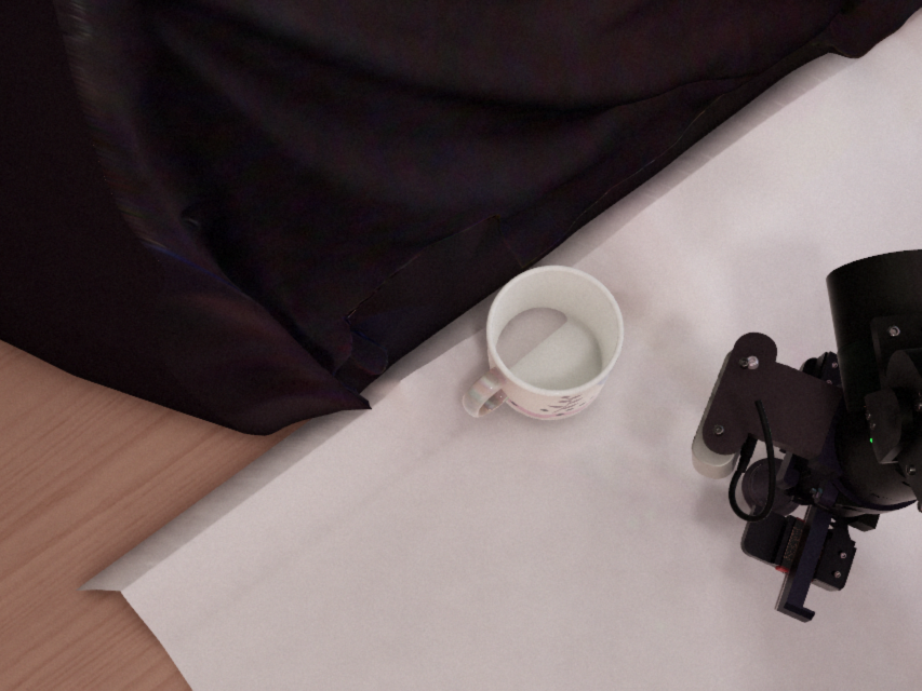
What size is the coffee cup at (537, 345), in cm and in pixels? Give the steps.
True size ≈ 8.0 cm
Opposite edges: (486, 330), (612, 369)
Size in pixels = √((612 - 486)² + (369 - 330)²) = 132 px
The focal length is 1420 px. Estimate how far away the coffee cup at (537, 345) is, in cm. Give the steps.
Depth = focal length × true size / size in pixels = 1420 × 8.0 / 132 = 86.1 cm
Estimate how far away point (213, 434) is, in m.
0.95
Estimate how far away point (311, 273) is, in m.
0.86
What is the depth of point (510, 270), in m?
0.95
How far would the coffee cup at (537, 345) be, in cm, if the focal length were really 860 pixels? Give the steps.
Depth = focal length × true size / size in pixels = 860 × 8.0 / 132 = 52.1 cm
